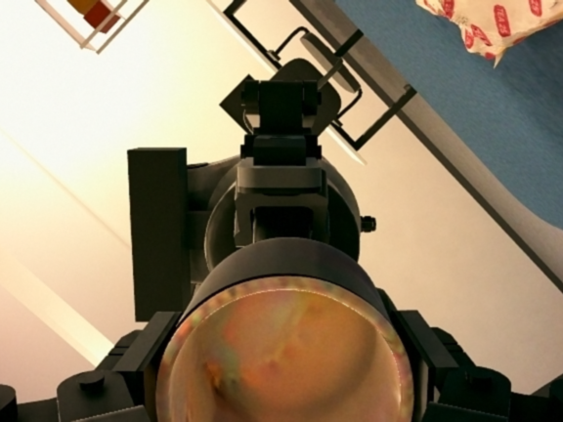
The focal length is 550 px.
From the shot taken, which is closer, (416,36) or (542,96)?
(542,96)

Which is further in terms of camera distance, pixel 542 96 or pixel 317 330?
pixel 542 96

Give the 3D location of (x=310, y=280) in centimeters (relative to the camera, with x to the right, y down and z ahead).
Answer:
(0.6, 1.5, 11.6)

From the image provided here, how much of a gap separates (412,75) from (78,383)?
0.676m

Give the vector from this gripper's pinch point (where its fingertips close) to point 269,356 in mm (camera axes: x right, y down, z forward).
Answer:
(-5, 4, 8)

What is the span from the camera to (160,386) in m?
0.121

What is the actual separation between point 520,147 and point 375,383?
1.652ft

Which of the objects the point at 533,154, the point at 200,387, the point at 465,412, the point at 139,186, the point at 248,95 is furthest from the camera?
the point at 533,154

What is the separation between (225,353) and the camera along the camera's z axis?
158 millimetres

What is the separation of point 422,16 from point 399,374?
45.5 cm

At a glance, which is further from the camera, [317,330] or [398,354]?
[317,330]

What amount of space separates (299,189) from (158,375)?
56mm

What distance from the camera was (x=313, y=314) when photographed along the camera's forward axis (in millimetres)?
155

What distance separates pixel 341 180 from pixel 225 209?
0.253 ft

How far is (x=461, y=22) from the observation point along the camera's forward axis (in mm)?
326

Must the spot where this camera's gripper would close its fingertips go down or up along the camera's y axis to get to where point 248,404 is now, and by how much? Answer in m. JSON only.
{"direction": "down", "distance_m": 0.019}

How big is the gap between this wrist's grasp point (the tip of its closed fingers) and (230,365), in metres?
0.020

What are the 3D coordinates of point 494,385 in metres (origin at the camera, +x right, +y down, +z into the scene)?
(0.041, 0.033, 0.103)

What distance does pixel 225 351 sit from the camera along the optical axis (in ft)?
0.517

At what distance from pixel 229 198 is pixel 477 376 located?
0.169m

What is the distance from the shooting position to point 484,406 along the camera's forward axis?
0.096m

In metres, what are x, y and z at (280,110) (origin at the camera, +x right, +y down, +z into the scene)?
(0.000, -0.033, 0.180)

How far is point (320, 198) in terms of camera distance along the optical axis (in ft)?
0.649

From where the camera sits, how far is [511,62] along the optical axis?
1.386 feet

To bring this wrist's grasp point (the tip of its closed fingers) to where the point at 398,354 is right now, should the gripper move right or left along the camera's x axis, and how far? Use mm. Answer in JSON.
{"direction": "right", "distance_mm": 24}

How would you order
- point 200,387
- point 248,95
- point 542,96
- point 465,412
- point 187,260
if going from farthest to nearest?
point 542,96 → point 187,260 → point 248,95 → point 200,387 → point 465,412

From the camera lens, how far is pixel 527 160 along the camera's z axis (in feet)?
1.949
